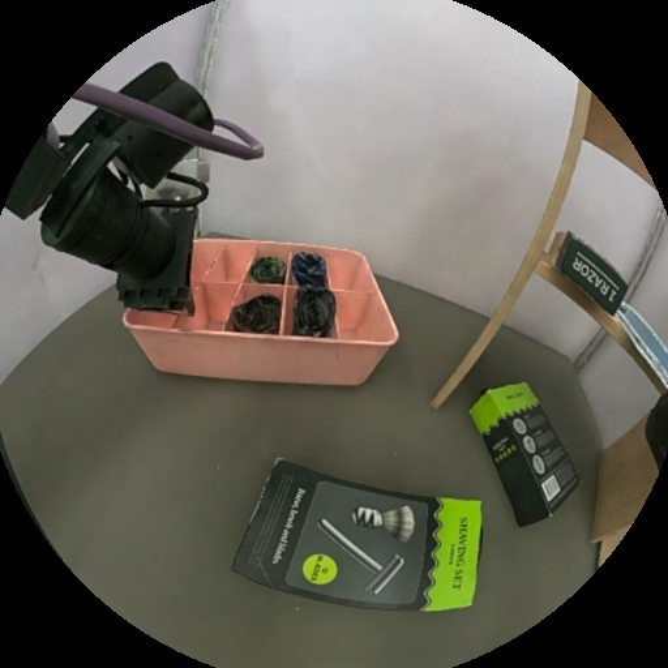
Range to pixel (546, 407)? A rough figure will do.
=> 32 centimetres
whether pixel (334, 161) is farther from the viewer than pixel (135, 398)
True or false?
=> True
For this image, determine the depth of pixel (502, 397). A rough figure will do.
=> 26 centimetres
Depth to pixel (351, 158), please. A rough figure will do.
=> 41 centimetres
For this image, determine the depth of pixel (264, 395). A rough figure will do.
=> 27 centimetres
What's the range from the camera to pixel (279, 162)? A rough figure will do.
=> 45 centimetres
